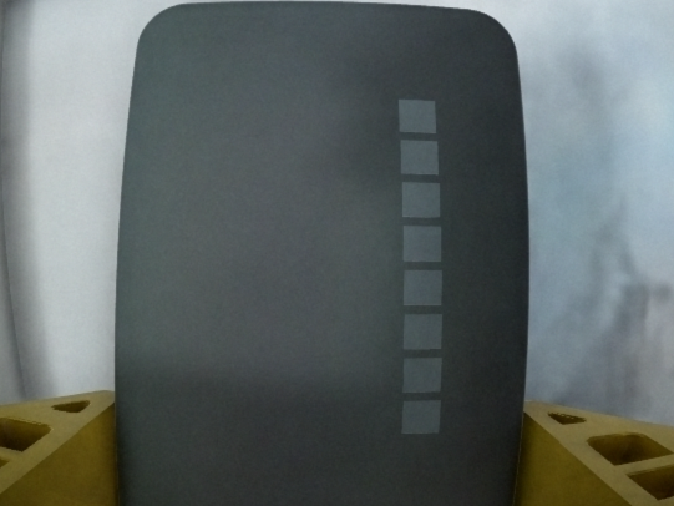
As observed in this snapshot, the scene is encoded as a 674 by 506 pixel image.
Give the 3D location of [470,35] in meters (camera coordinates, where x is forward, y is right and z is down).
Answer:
(0.084, 0.024, -0.038)

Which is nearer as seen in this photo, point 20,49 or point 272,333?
point 272,333

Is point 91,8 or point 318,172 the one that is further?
point 91,8

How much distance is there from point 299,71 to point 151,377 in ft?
0.184

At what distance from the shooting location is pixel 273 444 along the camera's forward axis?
0.080 meters

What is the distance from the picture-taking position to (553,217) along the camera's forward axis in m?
0.140

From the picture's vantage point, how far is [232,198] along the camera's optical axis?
0.081 metres

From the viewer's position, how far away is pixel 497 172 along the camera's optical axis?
83mm

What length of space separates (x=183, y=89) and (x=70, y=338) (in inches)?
2.77

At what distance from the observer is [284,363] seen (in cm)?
8.0

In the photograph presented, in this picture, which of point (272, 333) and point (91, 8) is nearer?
point (272, 333)

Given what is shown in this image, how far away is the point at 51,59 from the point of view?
4.50 inches

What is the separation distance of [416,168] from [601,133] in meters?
0.073

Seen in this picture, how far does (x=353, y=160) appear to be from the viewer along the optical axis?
0.082 metres

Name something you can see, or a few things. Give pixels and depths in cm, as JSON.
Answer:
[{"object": "dark grey power bank", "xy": [283, 226], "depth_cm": 8.1}]

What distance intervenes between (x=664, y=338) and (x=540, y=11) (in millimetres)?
99

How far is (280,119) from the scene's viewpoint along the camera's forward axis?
8.2 centimetres

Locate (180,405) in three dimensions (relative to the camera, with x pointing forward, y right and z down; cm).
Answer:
(7.9, -2.5, 2.5)
